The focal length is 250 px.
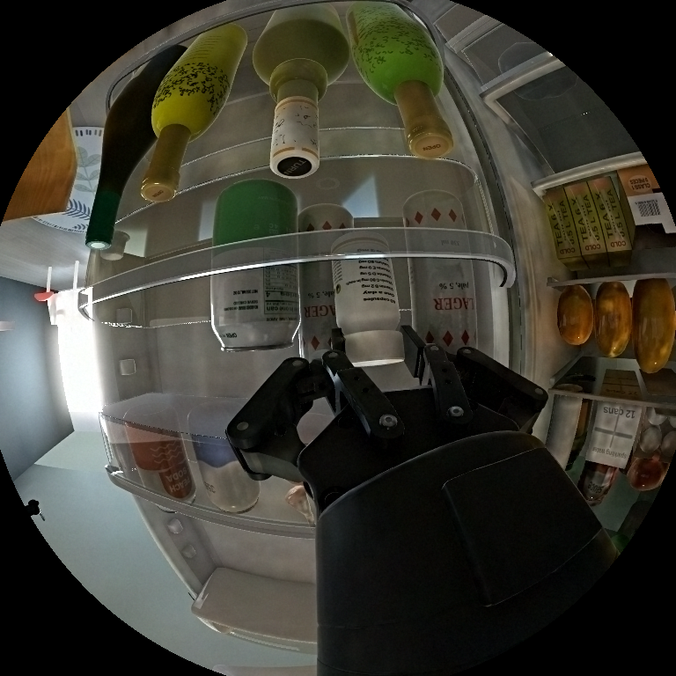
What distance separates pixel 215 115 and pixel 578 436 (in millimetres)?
691

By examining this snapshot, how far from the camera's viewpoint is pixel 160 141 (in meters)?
0.10

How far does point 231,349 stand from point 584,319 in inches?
17.71

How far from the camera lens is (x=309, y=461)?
69 mm

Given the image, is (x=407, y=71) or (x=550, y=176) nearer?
(x=407, y=71)

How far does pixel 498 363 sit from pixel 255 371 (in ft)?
0.76

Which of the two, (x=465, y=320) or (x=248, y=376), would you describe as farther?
(x=248, y=376)

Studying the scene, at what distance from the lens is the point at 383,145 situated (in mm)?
239

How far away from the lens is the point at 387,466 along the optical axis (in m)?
0.07

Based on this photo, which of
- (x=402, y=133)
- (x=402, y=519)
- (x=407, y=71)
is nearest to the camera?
(x=402, y=519)

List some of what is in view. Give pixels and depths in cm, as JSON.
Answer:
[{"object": "yellow bottle", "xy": [189, 111], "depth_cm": 10.3}, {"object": "green printed box", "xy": [585, 230], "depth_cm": 23.3}, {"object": "pale green bottle", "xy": [282, 67], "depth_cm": 9.1}]

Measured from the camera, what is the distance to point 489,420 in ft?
0.26

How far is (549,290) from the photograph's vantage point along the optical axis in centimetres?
30.0

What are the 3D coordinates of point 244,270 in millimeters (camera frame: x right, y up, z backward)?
(-57, 41, -137)

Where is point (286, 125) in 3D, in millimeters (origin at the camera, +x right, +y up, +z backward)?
(-29, 120, -99)

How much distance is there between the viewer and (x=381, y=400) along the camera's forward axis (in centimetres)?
8.5

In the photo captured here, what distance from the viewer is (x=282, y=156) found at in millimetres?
103

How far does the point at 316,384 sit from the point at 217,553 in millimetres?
456
